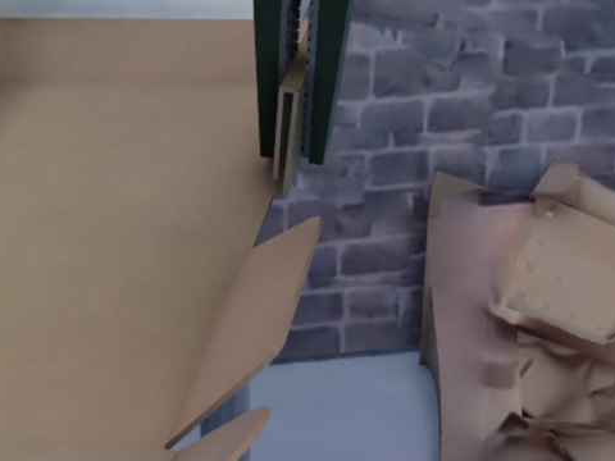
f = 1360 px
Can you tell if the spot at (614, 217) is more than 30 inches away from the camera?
yep

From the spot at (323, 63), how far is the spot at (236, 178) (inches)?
2.0 inches

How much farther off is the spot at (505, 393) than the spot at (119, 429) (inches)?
48.5 inches

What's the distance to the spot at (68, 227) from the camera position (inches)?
16.8 inches

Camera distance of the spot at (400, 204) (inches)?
63.8 inches

